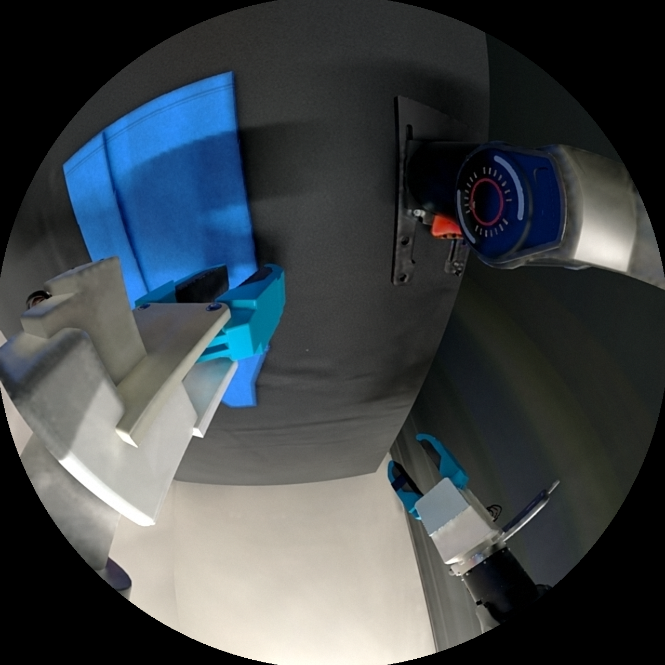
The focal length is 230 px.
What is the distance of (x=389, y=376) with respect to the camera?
1.292 feet

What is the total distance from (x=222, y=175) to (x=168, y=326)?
0.516ft

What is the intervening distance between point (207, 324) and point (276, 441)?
0.537m

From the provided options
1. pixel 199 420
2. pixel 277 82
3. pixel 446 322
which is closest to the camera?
pixel 199 420

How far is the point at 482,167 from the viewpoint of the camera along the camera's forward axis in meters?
0.072

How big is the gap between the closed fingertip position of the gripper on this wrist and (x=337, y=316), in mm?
126

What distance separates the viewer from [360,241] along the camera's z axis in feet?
0.738

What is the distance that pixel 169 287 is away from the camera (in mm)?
125

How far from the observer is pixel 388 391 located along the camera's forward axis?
42.9 cm

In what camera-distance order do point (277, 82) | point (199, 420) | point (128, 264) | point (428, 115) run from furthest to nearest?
point (128, 264)
point (428, 115)
point (277, 82)
point (199, 420)

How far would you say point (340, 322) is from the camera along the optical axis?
0.295 m

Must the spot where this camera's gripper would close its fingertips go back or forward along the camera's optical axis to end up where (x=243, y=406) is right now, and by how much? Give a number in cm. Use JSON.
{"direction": "forward", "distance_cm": 19.1}

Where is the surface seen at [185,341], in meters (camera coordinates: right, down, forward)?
(-0.051, 0.003, 0.070)

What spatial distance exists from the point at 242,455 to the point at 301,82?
784 millimetres

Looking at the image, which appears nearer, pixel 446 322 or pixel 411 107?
pixel 411 107

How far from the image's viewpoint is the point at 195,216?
174 millimetres

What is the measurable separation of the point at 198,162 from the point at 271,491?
1191mm

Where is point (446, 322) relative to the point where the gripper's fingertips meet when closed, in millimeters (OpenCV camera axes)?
(249, 37, 124)

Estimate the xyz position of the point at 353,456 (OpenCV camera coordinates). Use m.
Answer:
(0.070, 0.415, 0.697)

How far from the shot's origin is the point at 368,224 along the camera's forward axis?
0.698 feet

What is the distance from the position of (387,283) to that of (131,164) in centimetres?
31.1

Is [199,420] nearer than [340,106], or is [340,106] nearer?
[199,420]

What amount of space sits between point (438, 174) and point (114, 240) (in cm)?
31.1

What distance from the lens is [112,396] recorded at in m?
0.036

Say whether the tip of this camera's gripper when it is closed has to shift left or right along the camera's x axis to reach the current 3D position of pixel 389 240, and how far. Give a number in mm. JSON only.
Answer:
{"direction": "right", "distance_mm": 138}

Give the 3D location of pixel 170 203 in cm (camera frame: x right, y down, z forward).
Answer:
(-15.3, -12.2, 15.8)

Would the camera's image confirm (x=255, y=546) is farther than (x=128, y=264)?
Yes
